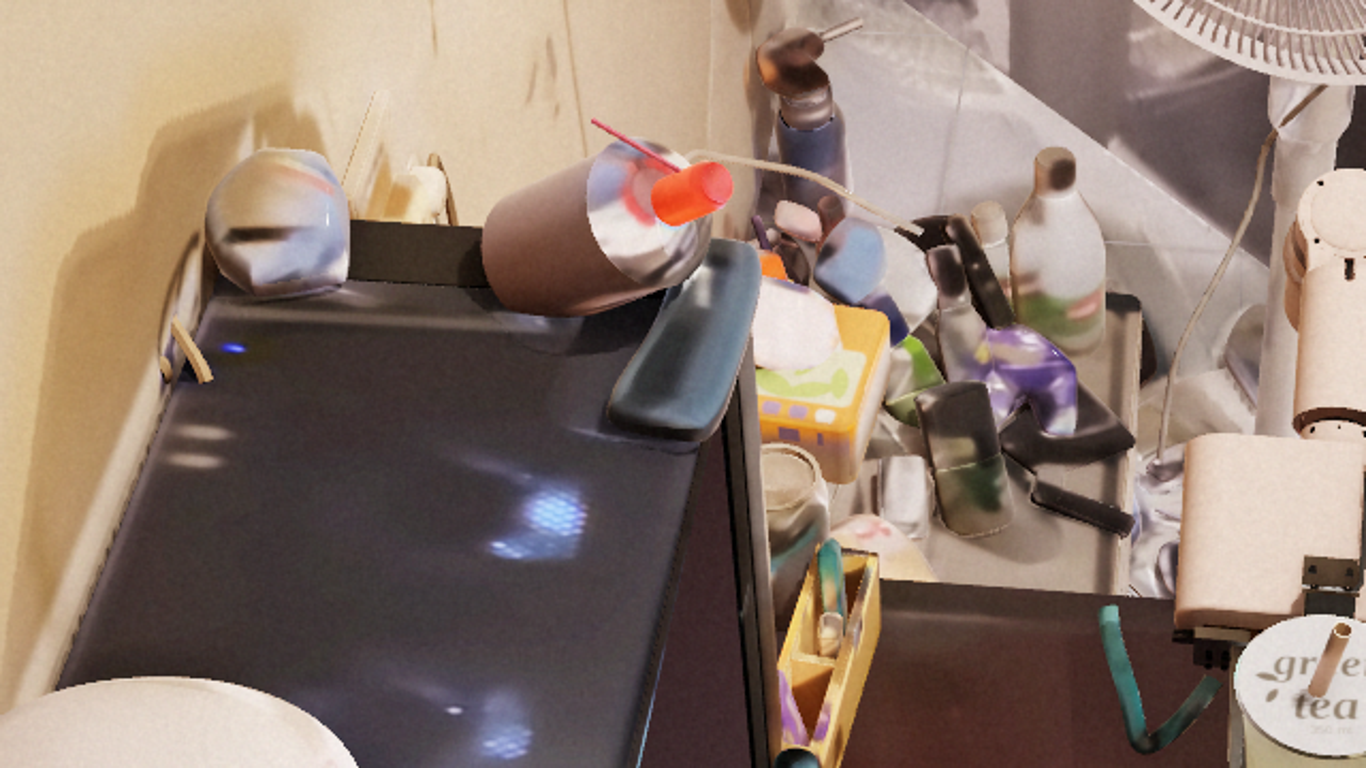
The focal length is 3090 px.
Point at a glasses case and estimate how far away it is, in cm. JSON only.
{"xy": [686, 397], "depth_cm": 124.9}
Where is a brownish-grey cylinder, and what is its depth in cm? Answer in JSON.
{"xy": [613, 214], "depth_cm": 126.3}
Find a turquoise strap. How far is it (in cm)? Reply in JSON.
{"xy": [1117, 668], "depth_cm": 168.7}
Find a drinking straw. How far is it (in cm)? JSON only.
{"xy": [1324, 668], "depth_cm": 140.9}
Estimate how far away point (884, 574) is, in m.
1.992
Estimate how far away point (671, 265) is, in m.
1.275
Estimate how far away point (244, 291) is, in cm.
134.7
